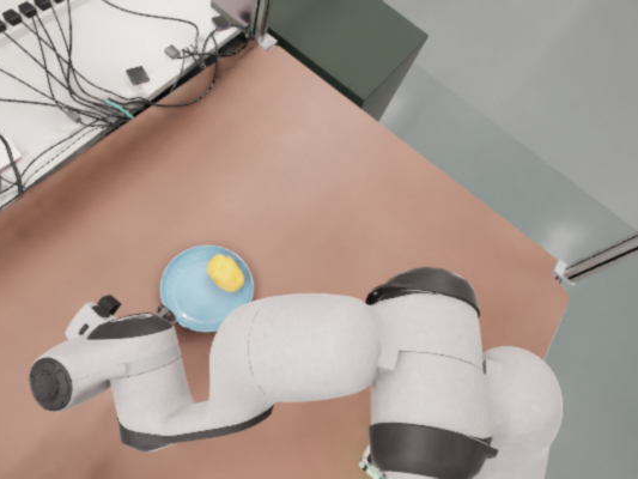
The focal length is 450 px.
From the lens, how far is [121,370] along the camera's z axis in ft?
1.910

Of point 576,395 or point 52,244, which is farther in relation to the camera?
point 576,395

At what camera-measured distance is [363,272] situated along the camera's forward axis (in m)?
1.140

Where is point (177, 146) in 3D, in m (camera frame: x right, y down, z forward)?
(-0.357, -0.235, 1.151)

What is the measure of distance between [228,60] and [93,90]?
0.369 m

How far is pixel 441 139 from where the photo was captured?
2.422 meters

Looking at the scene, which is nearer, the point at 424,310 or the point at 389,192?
the point at 424,310

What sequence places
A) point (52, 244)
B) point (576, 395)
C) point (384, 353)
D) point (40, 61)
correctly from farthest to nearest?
point (576, 395) > point (40, 61) > point (52, 244) > point (384, 353)

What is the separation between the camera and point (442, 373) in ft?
1.352

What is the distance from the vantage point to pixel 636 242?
1077mm

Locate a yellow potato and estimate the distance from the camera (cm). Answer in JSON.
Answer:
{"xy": [229, 280], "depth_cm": 99.0}

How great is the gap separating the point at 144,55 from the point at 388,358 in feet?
3.805

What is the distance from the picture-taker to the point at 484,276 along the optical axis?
1.228 metres

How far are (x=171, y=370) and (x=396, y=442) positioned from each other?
0.341 metres

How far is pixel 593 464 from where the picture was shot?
1.891 metres

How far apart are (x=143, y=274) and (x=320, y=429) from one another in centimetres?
50.8

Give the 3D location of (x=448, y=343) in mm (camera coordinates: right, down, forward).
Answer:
(122, 98, 427)

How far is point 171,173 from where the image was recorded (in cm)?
111.7
